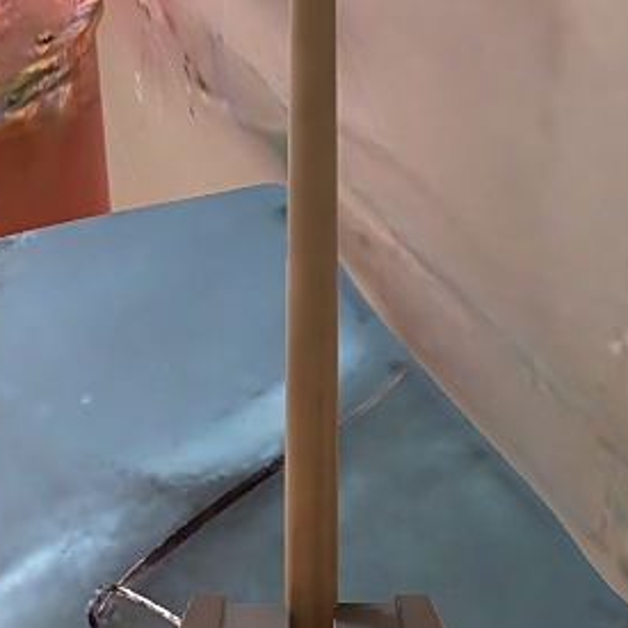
Could you work out the distance between the surface at 304,211 and the surface at 67,124? Answer in millimeters.
My estimate is 736 millimeters.
Please determine how far apart the surface at 304,69 and the surface at 334,473 are. Answer in millimeters.
Roughly 48 millimeters in a straight line.
From the camera's point of view, is the surface at 304,69 more than 250 millimeters away? Answer yes or no.
No
How far is the surface at 87,78 away from the surface at 282,455? Answer in millimeters.
About 422 millimeters.
Please tell me the depth of the surface at 92,19 as seen from the camera. Answer in millimeters.
Looks like 878 millimeters.
hey which is further back, the surface at 334,473 or the surface at 67,124
The surface at 67,124 sits farther back.
